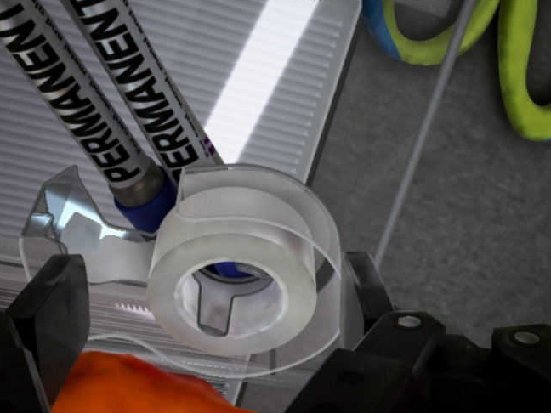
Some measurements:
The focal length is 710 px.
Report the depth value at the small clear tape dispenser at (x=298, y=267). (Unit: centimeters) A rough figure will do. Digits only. 17
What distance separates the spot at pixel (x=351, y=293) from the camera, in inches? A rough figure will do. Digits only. 6
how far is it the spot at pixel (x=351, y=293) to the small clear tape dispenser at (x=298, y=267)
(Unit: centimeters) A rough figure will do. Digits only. 3
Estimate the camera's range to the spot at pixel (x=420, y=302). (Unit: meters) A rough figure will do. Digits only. 0.27
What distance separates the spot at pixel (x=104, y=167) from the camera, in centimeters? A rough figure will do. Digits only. 18
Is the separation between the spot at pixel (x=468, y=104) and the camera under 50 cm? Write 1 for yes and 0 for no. 1
